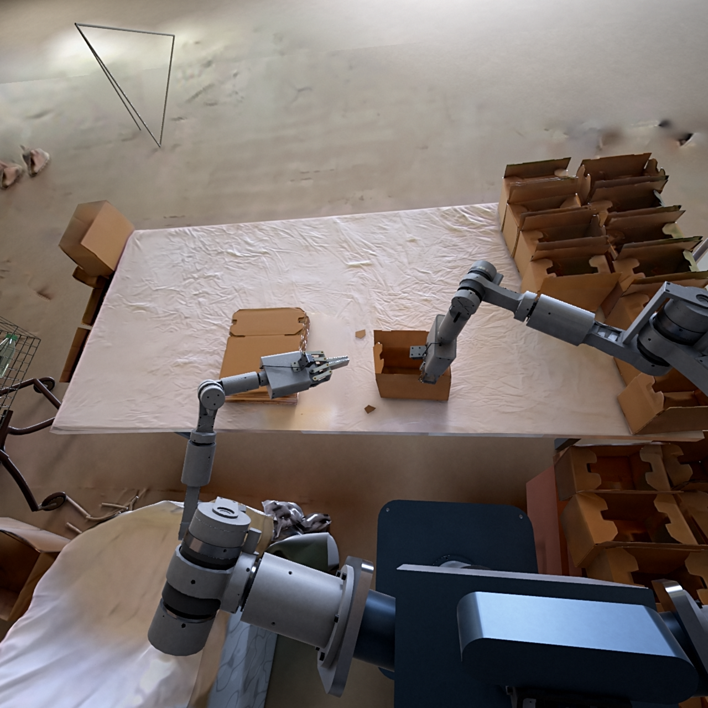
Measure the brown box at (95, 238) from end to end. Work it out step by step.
Real size ≈ 27.4 cm
Edges: (81, 268), (112, 205)
Apparent size = √((112 - 81)² + (268 - 205)²) = 70 px
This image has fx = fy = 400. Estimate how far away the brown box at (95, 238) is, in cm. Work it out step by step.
Depth = focal length · real size / apparent size = 400 · 27.4 / 70 = 156.6 cm
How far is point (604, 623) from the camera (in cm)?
29.3
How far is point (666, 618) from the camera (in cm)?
47.6
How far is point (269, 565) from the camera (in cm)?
52.1
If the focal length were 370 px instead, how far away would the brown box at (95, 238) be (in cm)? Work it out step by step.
Depth = focal length · real size / apparent size = 370 · 27.4 / 70 = 144.8 cm
